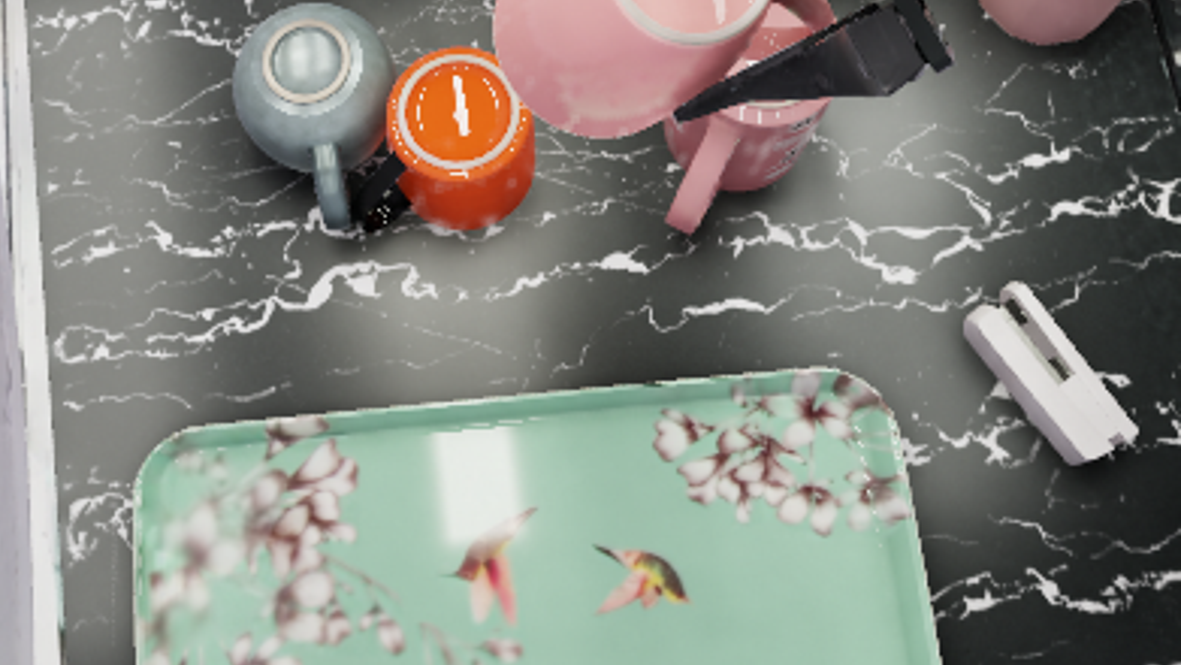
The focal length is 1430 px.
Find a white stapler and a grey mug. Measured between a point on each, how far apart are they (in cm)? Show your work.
White stapler: at (1049, 364), depth ≈ 80.6 cm
Grey mug: at (330, 55), depth ≈ 82.1 cm
Difference across the image ≈ 44.2 cm
Depth difference = 82.1 - 80.6 = 1.5 cm
Distance = sqrt(difference across the image^2 + depth difference^2) = sqrt(44.2^2 + 1.5^2) = 44.2 cm
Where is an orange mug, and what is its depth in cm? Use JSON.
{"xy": [487, 143], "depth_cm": 80.1}
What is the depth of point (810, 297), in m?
0.85
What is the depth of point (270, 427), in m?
0.83
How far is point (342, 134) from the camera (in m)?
0.82
